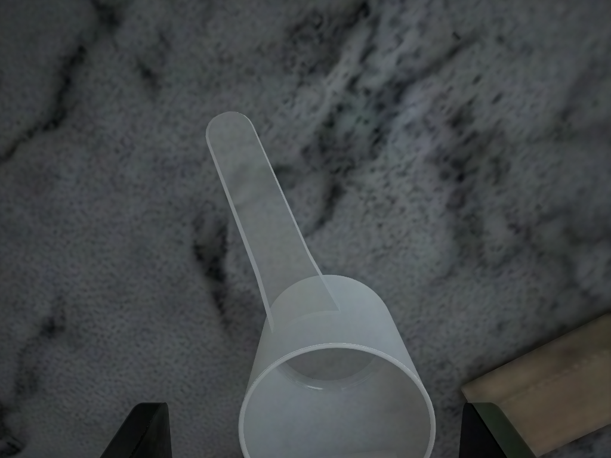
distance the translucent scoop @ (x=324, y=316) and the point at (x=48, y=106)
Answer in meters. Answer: My estimate is 0.106 m.
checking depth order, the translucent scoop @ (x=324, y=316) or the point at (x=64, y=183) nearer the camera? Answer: Pretty sure it's the translucent scoop @ (x=324, y=316).
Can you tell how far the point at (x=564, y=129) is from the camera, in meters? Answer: Looks like 0.121 m.
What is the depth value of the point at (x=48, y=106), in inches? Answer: 4.8 in.
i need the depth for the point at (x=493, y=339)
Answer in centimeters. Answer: Estimated at 13.7 cm.
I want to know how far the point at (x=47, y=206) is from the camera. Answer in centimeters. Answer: Around 12.9 cm.
